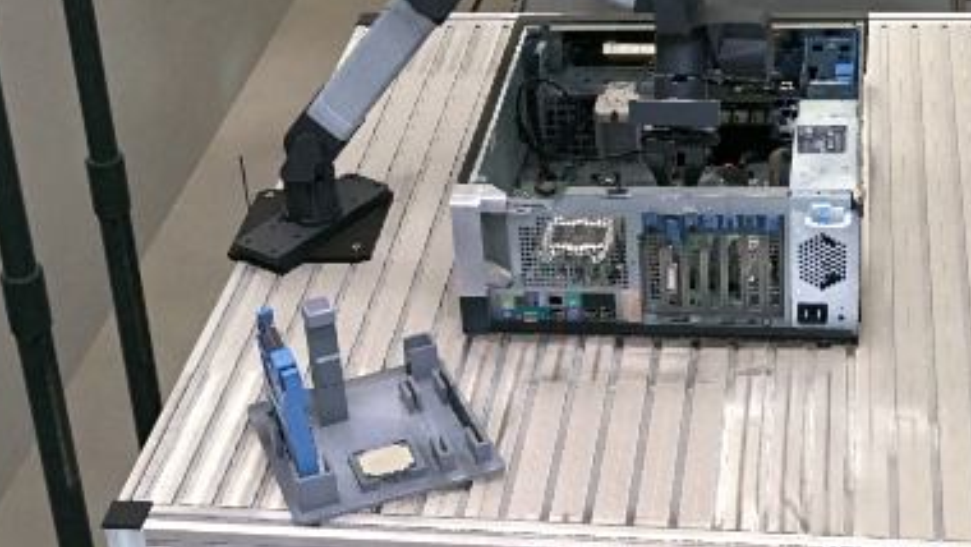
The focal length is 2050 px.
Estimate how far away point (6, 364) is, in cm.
314.2
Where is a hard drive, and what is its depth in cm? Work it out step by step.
Position in the image: (274, 369)
Edge pixels: (269, 306), (309, 477)
Apparent span = √((309 - 269)² + (477 - 306)²) = 176 px
Actual span ≈ 16.7 cm
Depth = focal length · actual span / apparent span = 2050 · 16.7 / 176 = 194.5 cm
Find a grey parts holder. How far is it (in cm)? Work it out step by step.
Position in the image: (374, 415)
Edge pixels: (315, 299), (401, 497)
Apparent span = √((401 - 315)² + (497 - 299)²) = 216 px
Actual span ≈ 21.2 cm
Depth = focal length · actual span / apparent span = 2050 · 21.2 / 216 = 201.2 cm
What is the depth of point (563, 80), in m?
2.466
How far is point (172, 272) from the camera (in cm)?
368.5
